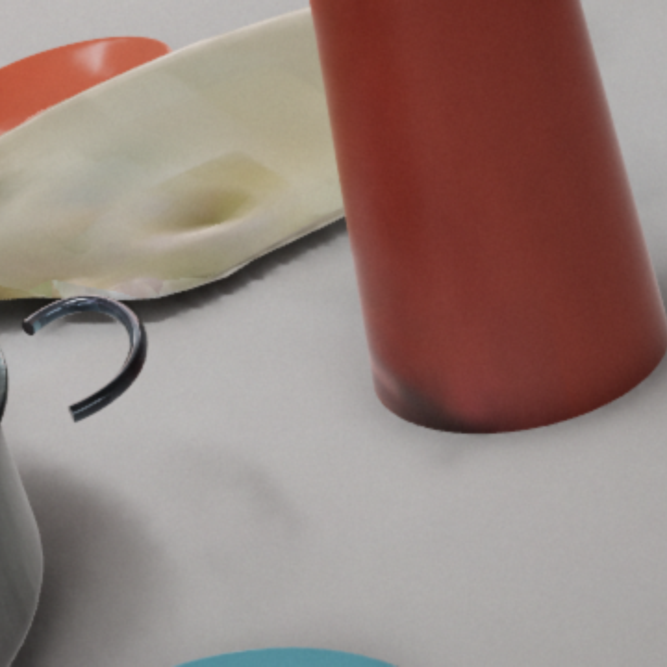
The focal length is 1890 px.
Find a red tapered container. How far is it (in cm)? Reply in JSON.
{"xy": [495, 156], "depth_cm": 24.7}
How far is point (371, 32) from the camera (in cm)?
24.5
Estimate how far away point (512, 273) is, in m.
0.253
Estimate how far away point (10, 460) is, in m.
0.253
